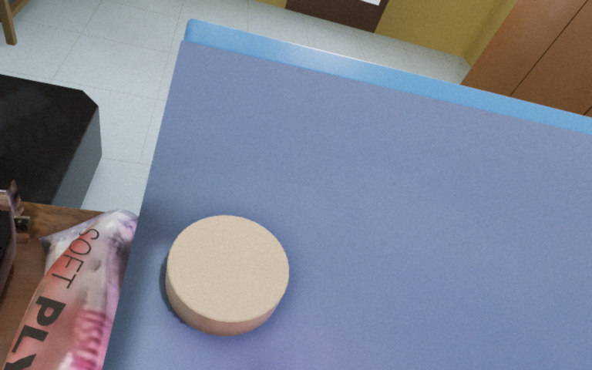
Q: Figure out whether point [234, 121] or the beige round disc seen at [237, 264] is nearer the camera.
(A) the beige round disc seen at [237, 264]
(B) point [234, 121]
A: A
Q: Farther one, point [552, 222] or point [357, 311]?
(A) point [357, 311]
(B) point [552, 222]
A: B
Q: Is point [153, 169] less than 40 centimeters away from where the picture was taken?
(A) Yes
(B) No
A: A
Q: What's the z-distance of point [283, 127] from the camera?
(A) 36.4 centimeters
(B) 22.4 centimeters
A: B
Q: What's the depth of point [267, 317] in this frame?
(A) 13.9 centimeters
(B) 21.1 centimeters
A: A
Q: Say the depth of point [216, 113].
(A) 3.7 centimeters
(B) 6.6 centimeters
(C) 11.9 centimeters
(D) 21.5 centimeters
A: D
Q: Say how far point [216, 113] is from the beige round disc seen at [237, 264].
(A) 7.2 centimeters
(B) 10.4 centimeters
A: B
